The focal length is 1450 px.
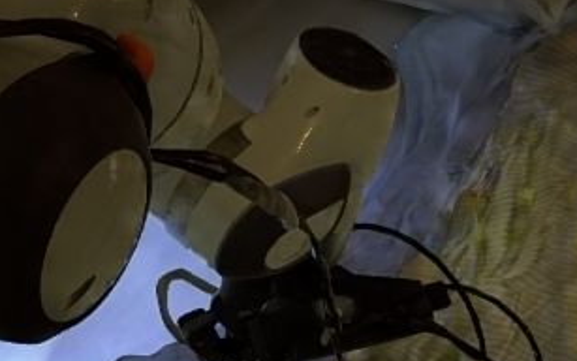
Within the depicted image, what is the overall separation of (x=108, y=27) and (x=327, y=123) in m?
0.331

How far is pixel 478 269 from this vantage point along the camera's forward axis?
1416 millimetres

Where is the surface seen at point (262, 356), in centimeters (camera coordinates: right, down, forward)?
(-1.8, 12.0, 99.2)

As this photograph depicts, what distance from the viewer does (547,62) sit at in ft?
5.294

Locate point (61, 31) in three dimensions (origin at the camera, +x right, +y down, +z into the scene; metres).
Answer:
(-0.083, -0.054, 0.527)

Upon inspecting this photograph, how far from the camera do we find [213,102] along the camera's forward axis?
705 millimetres

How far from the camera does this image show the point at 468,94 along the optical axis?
158.1cm

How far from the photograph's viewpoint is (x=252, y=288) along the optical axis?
1052 millimetres

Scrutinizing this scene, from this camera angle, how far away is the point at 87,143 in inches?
19.90

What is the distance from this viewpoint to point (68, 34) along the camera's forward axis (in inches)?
20.83

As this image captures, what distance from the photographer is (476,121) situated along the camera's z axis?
1538 mm

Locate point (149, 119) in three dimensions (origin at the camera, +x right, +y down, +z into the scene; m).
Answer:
(-0.056, -0.025, 0.584)

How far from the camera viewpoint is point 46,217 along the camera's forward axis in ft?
1.619
